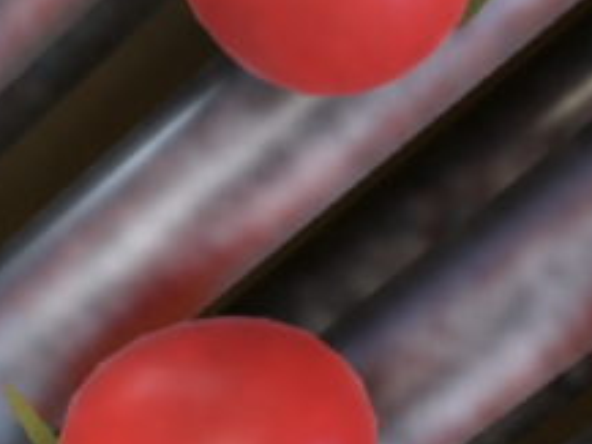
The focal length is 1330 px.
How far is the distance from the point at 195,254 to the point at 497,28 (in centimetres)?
3.6

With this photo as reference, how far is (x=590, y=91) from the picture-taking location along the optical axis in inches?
7.87

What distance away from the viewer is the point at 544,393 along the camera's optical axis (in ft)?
0.716

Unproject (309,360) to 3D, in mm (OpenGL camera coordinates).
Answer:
(1, -13, -125)

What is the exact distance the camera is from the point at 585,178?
138 millimetres

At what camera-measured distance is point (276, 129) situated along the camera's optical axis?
0.420 ft

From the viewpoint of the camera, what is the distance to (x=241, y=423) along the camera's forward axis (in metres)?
0.119

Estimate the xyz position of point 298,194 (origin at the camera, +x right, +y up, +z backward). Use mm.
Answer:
(0, 3, -131)

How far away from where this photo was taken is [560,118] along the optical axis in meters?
0.201

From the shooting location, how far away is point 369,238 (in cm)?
20.8

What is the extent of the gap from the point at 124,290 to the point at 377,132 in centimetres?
2.9

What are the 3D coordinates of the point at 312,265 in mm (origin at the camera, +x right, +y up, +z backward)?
(3, -7, -211)

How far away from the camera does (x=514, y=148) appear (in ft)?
0.663

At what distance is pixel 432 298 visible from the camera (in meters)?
0.142
